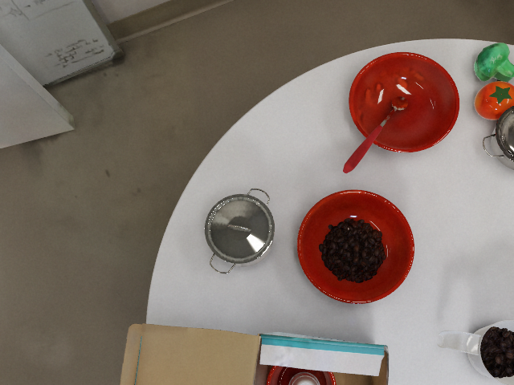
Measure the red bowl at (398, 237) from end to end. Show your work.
True size ≈ 16.2 cm
Edge pixels: (297, 246), (414, 246)
Size in the image = 414 - 297 = 117 px
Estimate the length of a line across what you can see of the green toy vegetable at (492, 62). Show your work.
True size ≈ 5.1 cm
Edge pixels: (474, 62), (509, 62)
Size in the image = 509 - 474 = 35 px
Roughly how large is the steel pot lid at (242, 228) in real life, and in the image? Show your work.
True size ≈ 9.9 cm
Edge pixels: (204, 228), (274, 228)
Size in the image = 274 - 204 = 70 px
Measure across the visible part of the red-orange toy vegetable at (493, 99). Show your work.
True size ≈ 5.8 cm
Edge pixels: (493, 81), (493, 120)
Size in the image = 120 - 81 = 39 px
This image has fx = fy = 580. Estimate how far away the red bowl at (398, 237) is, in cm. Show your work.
Distance = focal length × true size / size in the image = 580 × 16.2 / 117 = 80.3 cm
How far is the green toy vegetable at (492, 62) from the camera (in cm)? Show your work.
Distance = focal length × true size / size in the image = 580 × 5.1 / 35 = 84.5 cm
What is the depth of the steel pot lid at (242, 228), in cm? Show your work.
Distance = focal length × true size / size in the image = 580 × 9.9 / 70 = 82.0 cm
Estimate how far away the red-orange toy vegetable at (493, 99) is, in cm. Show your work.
Distance = focal length × true size / size in the image = 580 × 5.8 / 39 = 86.3 cm
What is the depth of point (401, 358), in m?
0.82
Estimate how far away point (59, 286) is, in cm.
163.8
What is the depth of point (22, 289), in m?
1.64
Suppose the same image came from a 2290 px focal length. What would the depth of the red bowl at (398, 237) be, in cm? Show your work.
Distance = focal length × true size / size in the image = 2290 × 16.2 / 117 = 317.1 cm
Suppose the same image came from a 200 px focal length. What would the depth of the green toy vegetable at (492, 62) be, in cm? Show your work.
Distance = focal length × true size / size in the image = 200 × 5.1 / 35 = 29.1 cm
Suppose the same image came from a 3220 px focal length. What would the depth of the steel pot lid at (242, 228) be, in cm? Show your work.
Distance = focal length × true size / size in the image = 3220 × 9.9 / 70 = 455.4 cm
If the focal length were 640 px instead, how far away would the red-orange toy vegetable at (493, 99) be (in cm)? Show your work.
Distance = focal length × true size / size in the image = 640 × 5.8 / 39 = 95.2 cm
